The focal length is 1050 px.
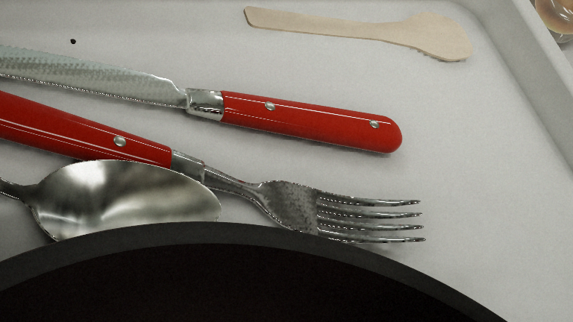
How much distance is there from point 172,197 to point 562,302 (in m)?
0.189

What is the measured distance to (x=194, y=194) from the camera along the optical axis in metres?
0.368

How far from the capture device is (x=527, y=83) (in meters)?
0.536

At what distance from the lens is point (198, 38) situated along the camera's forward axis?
45.1 cm

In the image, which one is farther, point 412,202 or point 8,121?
point 412,202

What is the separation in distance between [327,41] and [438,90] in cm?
6.1

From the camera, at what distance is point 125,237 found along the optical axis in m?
0.298

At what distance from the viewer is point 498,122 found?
0.515 meters

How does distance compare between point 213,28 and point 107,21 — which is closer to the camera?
point 107,21

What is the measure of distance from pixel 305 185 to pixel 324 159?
2.3cm

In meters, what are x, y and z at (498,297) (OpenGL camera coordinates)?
(0.089, -0.057, -0.441)

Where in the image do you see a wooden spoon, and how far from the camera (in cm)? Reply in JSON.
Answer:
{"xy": [451, 35], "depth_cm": 53.8}

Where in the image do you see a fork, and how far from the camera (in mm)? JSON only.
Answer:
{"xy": [46, 132], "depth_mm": 370}

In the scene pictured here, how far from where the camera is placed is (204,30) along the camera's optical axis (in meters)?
0.456

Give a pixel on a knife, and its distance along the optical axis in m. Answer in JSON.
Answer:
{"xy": [319, 128], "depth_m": 0.438}

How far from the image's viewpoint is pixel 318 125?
0.438 m

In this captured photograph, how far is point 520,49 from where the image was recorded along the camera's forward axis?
21.25 inches

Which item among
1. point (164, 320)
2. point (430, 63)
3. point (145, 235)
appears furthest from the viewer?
point (430, 63)

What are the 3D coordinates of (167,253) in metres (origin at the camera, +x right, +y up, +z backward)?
(-0.035, -0.027, -0.306)

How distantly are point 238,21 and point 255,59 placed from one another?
2.2 centimetres
